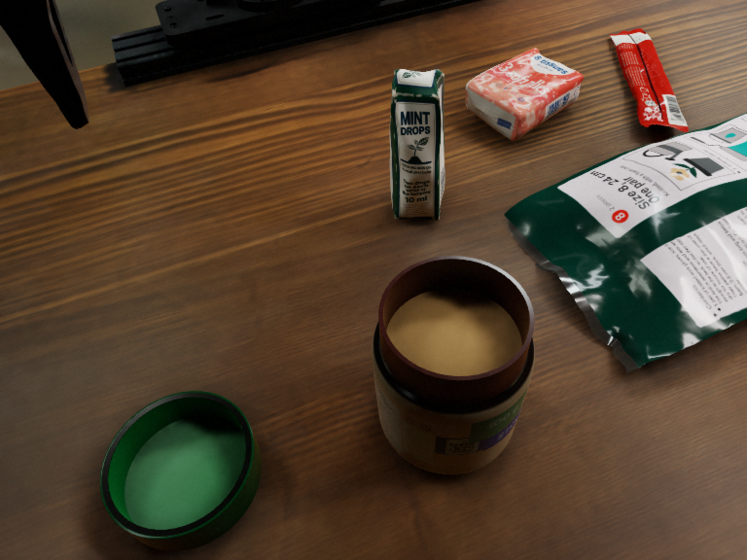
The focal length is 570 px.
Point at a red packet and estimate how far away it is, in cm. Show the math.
Position in the image: (656, 87)
Opposite edges: (630, 90), (666, 75)
Span in pixels = √((666 − 630)² + (90 − 75)²) = 39 px
True span ≈ 2.9 cm
Distance = focal length × true span / span in pixels = 570 × 2.9 / 39 = 42.4 cm
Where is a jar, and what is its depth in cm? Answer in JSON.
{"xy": [456, 423], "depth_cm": 21.7}
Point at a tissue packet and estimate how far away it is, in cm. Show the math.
Position in the image: (511, 102)
Opposite edges: (480, 118), (563, 65)
Span in pixels = √((563 − 480)² + (118 − 65)²) = 98 px
True span ≈ 7.6 cm
Distance = focal length × true span / span in pixels = 570 × 7.6 / 98 = 44.2 cm
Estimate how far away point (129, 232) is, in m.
0.378
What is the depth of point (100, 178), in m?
0.416
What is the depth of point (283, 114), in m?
0.457
